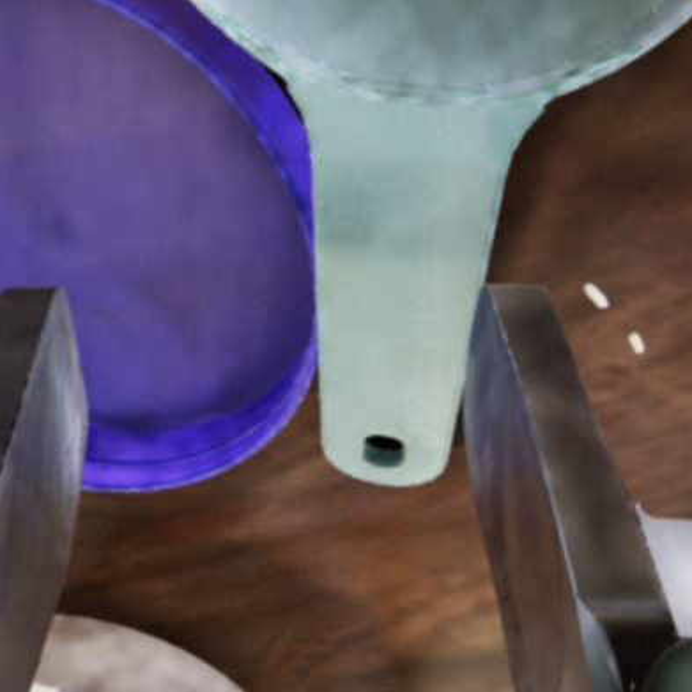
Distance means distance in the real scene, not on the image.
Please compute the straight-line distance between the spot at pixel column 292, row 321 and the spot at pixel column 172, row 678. 8.9 cm.
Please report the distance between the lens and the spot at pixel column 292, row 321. 15.2 cm.
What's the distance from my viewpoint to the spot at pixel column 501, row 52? 10.0 cm.
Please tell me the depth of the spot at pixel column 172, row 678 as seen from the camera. 19.4 cm.
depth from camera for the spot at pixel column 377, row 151 10.2 cm.
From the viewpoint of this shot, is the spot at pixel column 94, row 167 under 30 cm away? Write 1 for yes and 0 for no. 1
